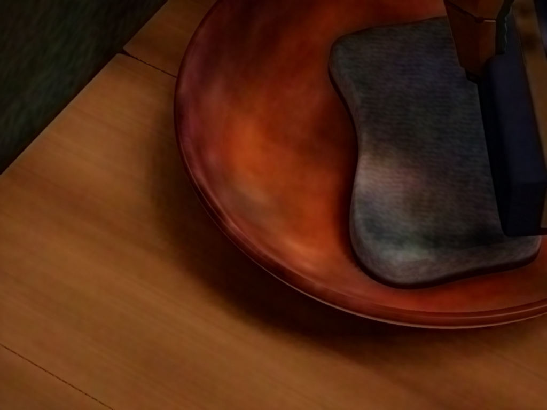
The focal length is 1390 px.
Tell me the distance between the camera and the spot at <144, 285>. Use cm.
~55.3 cm
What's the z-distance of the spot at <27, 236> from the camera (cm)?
~56.8 cm
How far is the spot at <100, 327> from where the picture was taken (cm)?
~54.2 cm
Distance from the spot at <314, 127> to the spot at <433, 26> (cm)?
~6.7 cm
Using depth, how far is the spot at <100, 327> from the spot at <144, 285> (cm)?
~2.5 cm
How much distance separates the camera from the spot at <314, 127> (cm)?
~58.9 cm
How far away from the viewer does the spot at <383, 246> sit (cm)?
~52.5 cm
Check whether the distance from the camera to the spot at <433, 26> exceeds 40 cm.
yes
